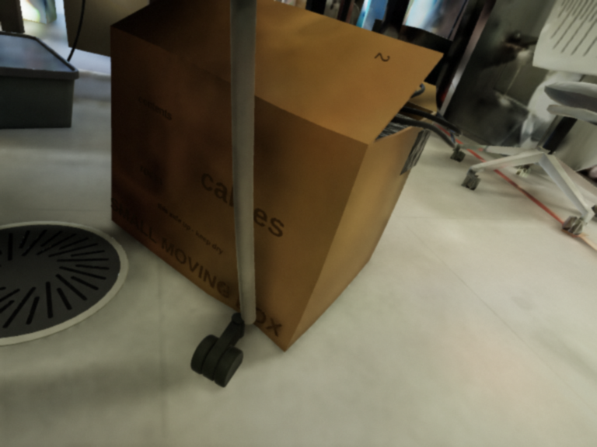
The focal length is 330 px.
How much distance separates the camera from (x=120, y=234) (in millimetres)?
579

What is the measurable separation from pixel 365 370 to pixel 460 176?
1.159m

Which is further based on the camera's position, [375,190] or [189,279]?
[189,279]

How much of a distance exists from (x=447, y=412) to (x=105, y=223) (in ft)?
2.029

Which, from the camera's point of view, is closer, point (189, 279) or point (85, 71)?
point (189, 279)

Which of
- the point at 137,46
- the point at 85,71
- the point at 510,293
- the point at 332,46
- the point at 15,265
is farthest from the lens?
the point at 85,71

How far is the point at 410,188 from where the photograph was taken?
1.120m

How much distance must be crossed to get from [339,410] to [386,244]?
43.4 centimetres

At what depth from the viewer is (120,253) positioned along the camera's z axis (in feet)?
1.763

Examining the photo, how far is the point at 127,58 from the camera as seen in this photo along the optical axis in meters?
0.450

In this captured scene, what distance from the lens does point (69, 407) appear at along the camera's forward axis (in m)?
0.343

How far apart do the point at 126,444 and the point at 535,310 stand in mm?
759

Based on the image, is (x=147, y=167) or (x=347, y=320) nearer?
(x=147, y=167)

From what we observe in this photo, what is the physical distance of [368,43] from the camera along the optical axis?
0.382m

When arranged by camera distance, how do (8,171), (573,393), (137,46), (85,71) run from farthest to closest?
(85,71), (8,171), (573,393), (137,46)

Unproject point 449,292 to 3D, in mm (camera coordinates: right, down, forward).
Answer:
(307, 140, 676)

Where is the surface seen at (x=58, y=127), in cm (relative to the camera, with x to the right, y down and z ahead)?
(-62.0, -24.8, 86.2)

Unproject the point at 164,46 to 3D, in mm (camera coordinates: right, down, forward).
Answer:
(-165, -218, 410)

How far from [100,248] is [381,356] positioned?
470 mm

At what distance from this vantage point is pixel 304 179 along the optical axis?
0.352 metres

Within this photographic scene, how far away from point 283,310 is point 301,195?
0.547 feet

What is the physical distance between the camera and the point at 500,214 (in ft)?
3.694

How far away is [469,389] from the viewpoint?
19.05 inches
